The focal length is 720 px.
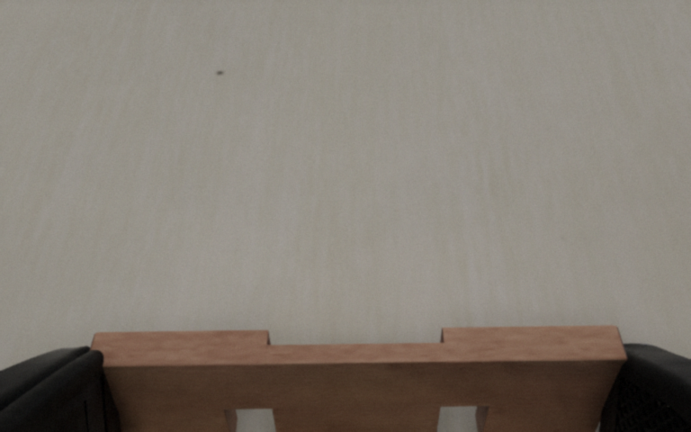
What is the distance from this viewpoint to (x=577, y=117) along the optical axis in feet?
0.613

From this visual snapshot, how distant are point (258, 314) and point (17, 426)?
0.082 meters

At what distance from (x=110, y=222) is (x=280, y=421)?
8.5 centimetres

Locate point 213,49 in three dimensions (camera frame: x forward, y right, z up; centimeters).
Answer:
(21.4, -3.9, 4.9)

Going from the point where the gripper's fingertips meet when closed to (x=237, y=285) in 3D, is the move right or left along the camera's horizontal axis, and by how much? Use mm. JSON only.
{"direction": "left", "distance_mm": 25}

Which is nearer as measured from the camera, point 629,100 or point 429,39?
point 629,100

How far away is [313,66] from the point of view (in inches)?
8.12

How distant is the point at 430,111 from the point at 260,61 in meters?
0.053

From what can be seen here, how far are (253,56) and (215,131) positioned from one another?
3.2 centimetres

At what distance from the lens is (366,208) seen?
172 mm

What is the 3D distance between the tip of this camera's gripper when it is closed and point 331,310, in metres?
0.048

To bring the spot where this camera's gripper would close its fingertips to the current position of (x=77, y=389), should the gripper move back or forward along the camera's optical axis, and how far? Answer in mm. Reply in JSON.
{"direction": "back", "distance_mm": 17}

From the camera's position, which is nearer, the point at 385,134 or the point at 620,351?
the point at 620,351

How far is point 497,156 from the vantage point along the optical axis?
7.09 inches

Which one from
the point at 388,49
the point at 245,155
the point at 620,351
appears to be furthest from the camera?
the point at 388,49

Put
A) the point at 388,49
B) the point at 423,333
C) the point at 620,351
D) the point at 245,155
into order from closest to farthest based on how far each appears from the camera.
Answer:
the point at 620,351, the point at 423,333, the point at 245,155, the point at 388,49

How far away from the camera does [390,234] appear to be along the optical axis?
16.7 cm

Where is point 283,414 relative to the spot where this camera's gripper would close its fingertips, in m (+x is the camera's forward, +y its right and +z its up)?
(0.001, -0.011, -0.002)

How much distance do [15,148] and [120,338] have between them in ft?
0.368

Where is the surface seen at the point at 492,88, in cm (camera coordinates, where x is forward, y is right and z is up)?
(19.6, 4.0, 3.4)

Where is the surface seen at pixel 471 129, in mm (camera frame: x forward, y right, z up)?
(187, 33, 22)

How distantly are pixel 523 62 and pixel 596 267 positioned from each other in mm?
70

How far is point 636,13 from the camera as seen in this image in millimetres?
213

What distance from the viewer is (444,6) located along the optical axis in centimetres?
22.0

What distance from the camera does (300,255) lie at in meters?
0.165

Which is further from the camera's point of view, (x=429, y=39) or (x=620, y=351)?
(x=429, y=39)

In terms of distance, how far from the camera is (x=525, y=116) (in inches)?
7.41
